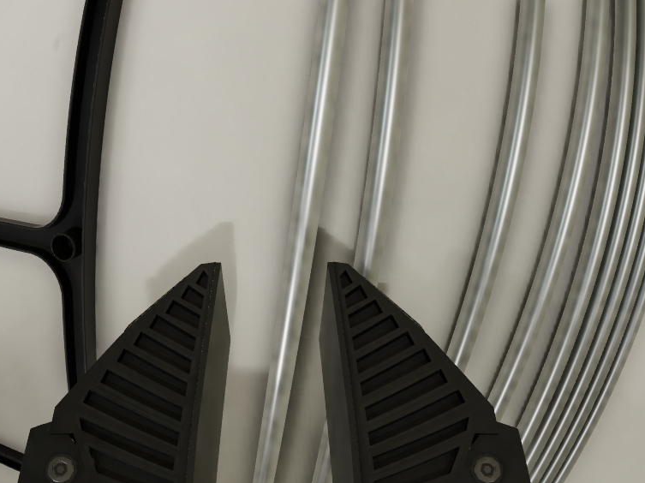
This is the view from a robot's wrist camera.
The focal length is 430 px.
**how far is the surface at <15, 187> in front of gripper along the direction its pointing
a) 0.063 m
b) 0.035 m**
a)

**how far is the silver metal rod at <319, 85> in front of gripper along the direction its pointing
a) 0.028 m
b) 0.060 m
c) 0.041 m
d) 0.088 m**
b)

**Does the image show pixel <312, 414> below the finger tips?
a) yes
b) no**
a)

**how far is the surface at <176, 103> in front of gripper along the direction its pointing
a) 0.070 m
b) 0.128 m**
a)

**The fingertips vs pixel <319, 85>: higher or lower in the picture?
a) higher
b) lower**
b)

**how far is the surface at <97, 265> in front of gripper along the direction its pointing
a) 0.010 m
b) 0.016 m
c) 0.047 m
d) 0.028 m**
c)

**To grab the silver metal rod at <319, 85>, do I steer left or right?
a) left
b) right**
b)

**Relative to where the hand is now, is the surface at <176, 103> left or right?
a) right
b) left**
b)

